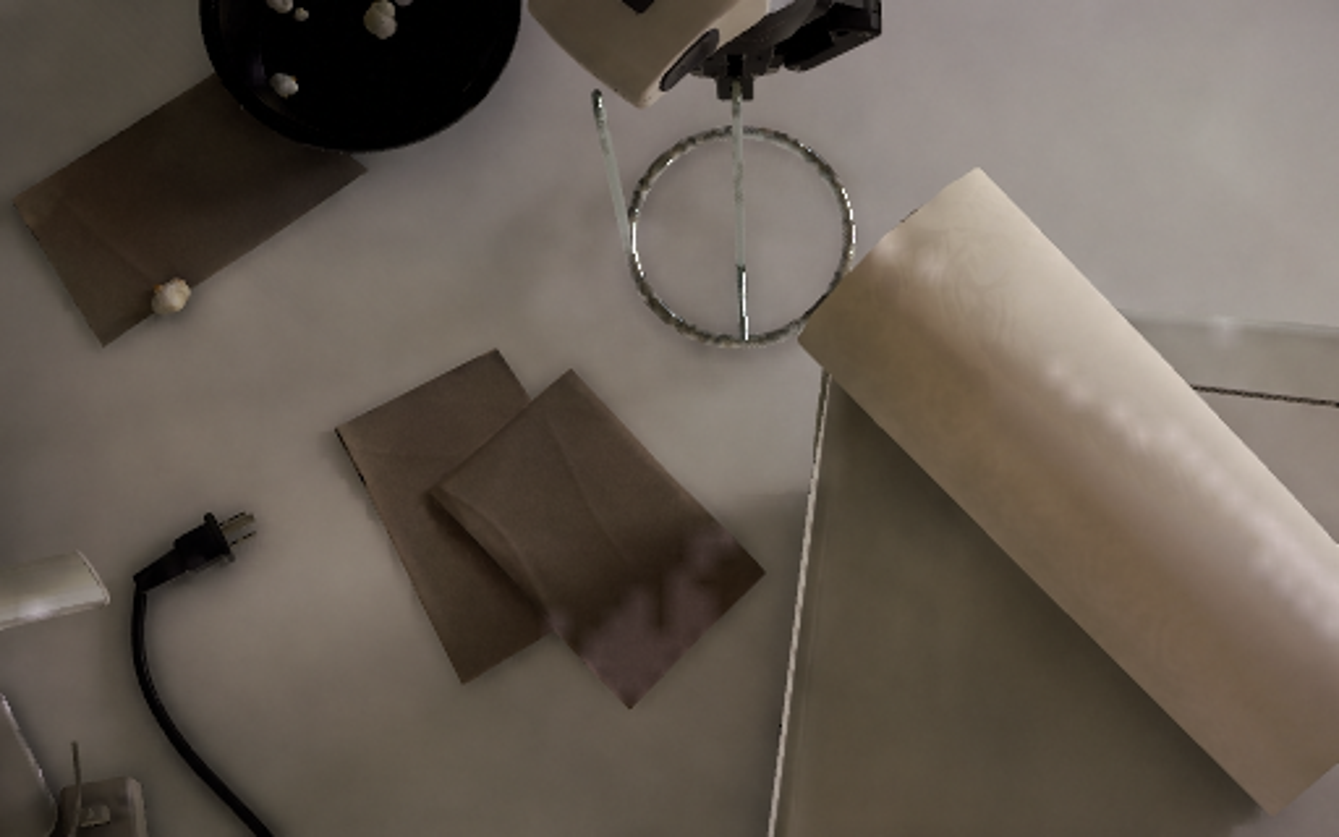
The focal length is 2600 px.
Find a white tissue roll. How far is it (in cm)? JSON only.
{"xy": [1240, 657], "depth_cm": 104.3}
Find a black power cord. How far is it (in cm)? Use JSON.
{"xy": [176, 563], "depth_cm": 144.2}
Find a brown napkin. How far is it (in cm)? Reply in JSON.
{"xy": [417, 448], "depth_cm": 147.1}
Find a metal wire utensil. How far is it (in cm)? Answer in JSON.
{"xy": [605, 137], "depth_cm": 125.8}
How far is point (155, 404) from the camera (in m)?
1.483
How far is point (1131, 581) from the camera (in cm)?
105.6
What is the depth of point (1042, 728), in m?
1.115
